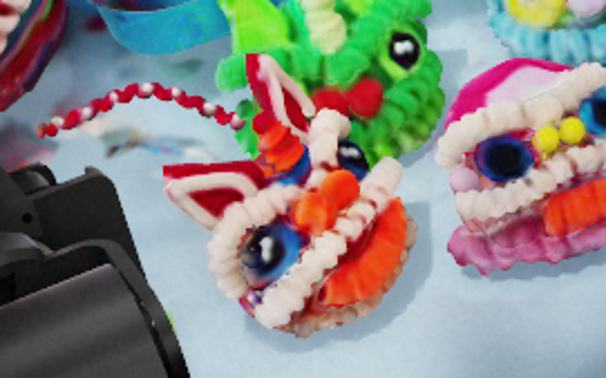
> Relative to the camera, is the surface at (374, 86) farther off than the surface at (130, 247)? Reply YES or NO.
YES
> How far is it from the surface at (598, 197) over to the surface at (385, 193)? No need to be exact. Spell it out.
eight centimetres
> How far is the surface at (374, 86) away from the surface at (575, 244)? No need to be exact. Spell it out.
ten centimetres
